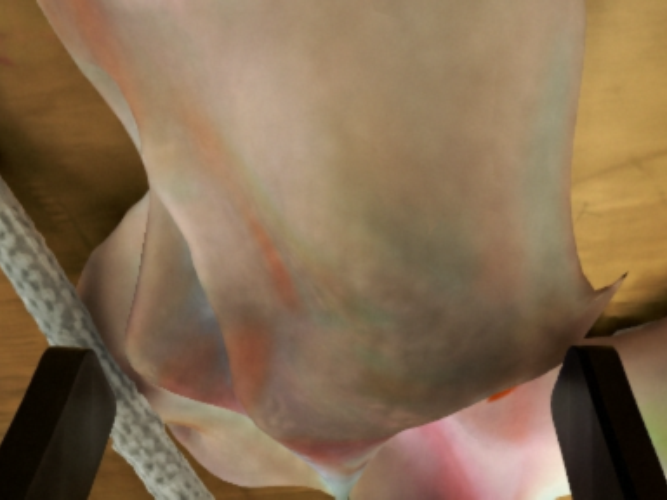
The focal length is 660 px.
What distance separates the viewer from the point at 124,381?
192 millimetres

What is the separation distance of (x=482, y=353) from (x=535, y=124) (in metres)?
0.04

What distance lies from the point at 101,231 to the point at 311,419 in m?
0.10

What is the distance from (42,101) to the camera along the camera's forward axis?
0.17 metres

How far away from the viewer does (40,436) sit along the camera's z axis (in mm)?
103

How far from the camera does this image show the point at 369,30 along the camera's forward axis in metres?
0.10

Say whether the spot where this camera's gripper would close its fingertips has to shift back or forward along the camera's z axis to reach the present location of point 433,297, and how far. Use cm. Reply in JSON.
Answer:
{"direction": "back", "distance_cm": 3.2}

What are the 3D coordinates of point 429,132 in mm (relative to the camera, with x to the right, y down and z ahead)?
(14, -17, 98)

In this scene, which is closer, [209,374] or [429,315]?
[429,315]

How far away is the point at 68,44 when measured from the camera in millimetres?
124

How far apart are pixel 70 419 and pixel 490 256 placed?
0.239ft

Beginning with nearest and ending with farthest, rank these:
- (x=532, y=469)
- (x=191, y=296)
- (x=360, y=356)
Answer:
(x=360, y=356) → (x=191, y=296) → (x=532, y=469)

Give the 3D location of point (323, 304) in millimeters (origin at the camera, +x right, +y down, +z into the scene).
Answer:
(-2, 9, 111)

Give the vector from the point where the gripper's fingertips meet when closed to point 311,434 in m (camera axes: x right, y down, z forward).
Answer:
(-0.005, 0.027, 0.010)

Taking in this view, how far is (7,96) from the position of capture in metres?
0.17

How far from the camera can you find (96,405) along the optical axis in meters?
0.12

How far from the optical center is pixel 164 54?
4.07 inches

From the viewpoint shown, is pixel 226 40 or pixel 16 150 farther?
pixel 16 150

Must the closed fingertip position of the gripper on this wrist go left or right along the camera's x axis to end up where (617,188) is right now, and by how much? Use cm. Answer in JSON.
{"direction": "right", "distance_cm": 7.8}

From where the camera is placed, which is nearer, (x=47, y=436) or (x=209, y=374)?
(x=47, y=436)

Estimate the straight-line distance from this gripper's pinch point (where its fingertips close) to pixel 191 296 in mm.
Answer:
38

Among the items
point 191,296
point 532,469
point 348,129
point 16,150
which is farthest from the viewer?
point 532,469

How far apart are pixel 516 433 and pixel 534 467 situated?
0.066ft

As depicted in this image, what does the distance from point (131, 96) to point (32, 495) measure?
66 mm

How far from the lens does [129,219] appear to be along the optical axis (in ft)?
0.59

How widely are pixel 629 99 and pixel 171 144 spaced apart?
0.11 m

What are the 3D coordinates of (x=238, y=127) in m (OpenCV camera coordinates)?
(-0.014, -0.018, 0.099)
